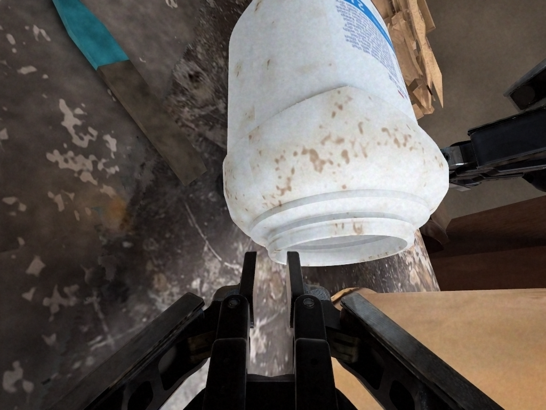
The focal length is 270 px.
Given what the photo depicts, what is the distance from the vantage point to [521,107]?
29.8 centimetres

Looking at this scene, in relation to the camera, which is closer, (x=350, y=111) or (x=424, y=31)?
(x=350, y=111)

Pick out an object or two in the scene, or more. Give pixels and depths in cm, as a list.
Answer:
- white plastic jar [331, 178]: 11.6 cm
- wood splinter [401, 20]: 76.3 cm
- putty knife [150, 105]: 16.1 cm

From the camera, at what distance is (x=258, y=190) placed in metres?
0.130

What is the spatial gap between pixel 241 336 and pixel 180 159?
0.110m

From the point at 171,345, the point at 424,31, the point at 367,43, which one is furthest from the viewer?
the point at 424,31

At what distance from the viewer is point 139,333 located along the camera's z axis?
3.84 inches

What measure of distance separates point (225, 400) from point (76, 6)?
196 mm

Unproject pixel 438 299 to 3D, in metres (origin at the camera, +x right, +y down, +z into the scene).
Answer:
(0.112, 0.064, 0.184)

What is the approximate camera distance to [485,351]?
0.135 metres

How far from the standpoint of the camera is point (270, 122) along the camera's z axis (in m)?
0.129

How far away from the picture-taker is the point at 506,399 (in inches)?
4.67

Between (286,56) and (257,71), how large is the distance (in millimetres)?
21

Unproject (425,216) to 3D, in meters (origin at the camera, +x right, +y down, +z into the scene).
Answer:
(0.081, 0.006, 0.145)

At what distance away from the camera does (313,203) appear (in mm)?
122

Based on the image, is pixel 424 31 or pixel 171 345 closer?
pixel 171 345

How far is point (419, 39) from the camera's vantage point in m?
0.726

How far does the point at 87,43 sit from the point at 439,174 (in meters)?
0.190
